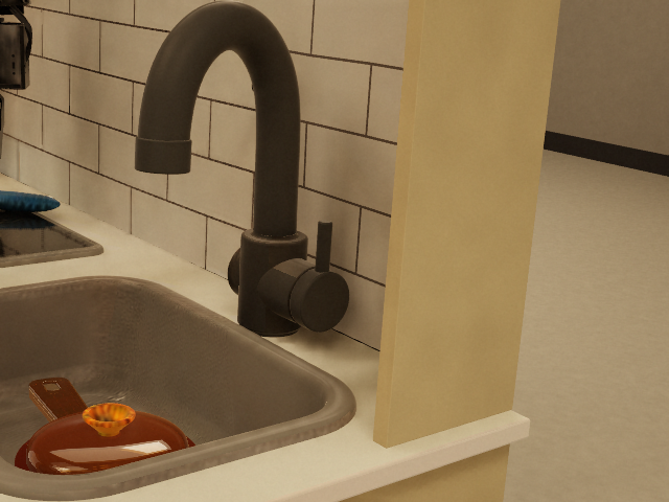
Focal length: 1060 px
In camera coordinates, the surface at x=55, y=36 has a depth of eight hundred nineteen millimetres.
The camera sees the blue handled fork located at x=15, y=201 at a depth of seven hundred seventy-six millimetres.
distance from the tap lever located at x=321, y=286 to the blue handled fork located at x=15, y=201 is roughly three hundred thirty-two millimetres
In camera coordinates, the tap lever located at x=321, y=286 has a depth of five hundred forty millimetres.
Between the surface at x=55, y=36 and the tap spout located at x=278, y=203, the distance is three hundred fifty-one millimetres.
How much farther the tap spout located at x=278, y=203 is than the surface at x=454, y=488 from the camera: seventy-five millimetres.
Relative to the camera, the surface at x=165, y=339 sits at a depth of six hundred thirteen millimetres.
